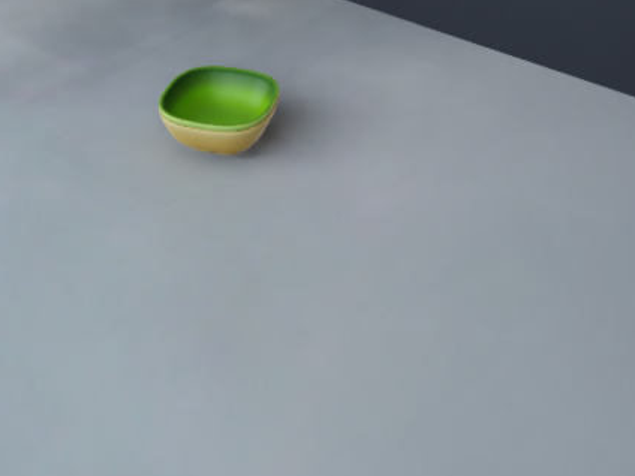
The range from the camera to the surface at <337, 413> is 659 mm.
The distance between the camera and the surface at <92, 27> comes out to 1067 mm.
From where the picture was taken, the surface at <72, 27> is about 1066 mm away.
